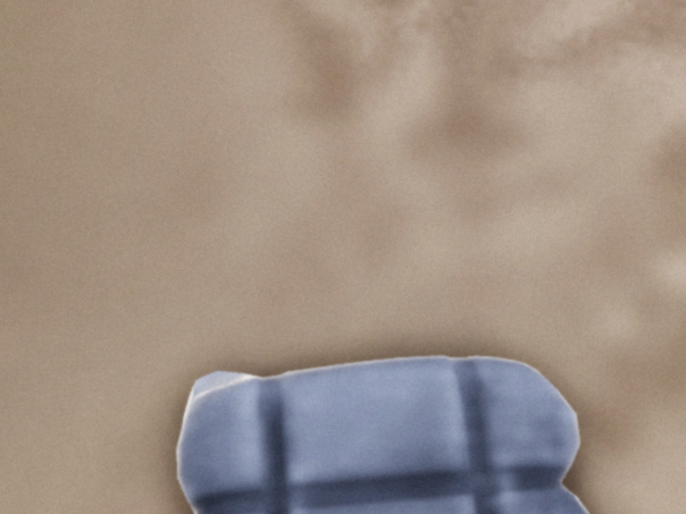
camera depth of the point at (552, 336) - 180 millimetres
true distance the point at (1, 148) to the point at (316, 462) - 69 millimetres
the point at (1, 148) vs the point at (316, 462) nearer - The point at (316, 462)
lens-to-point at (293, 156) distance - 190 millimetres
